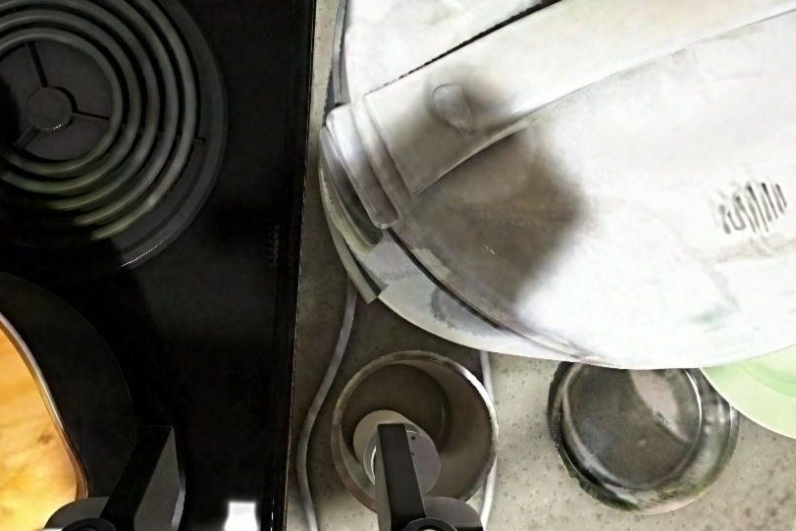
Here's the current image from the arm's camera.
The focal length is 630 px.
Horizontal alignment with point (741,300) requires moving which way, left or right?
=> Going by the photo, right.
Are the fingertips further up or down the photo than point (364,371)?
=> In the photo, the fingertips appear further down.
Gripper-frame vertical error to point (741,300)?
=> That's 1.1 cm up, gripper frame.
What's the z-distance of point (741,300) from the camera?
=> Point (741,300) sits about 24.4 cm away.
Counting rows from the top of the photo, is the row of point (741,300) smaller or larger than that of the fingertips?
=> The row number is smaller for point (741,300).
